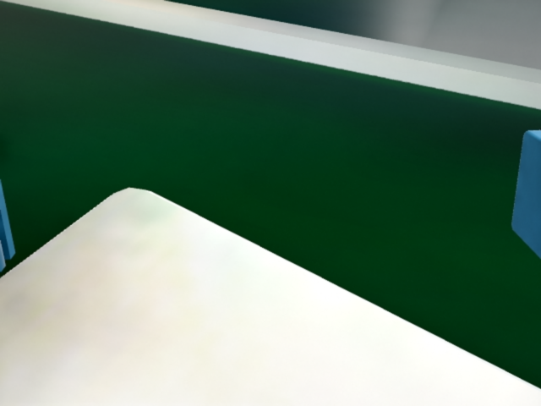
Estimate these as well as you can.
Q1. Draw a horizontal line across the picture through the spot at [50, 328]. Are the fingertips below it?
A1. No.

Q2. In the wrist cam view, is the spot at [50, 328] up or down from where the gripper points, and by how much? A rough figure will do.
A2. Down by 8 centimeters.

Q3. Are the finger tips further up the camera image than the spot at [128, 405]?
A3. Yes.

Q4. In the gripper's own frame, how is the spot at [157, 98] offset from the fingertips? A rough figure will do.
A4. Left by 5 centimeters, then down by 5 centimeters, then forward by 27 centimeters.

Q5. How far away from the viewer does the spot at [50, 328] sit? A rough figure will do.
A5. 19 centimeters.

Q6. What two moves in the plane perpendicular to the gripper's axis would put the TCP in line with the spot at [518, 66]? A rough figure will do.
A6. Right by 16 centimeters, then down by 3 centimeters.

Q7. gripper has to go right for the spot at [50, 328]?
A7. No.

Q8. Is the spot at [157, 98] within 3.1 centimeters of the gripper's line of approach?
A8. No.

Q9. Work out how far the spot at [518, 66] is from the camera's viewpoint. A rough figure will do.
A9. 37 centimeters.

